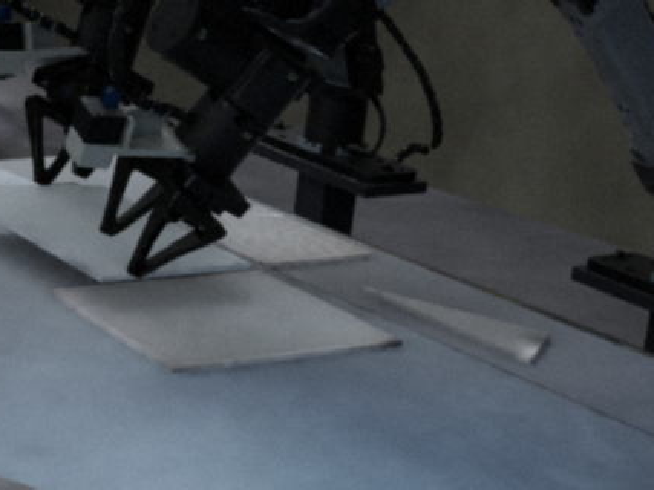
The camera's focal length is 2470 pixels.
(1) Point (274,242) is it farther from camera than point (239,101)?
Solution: yes
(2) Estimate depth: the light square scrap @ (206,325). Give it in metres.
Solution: 1.89
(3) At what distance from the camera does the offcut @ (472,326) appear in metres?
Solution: 2.04
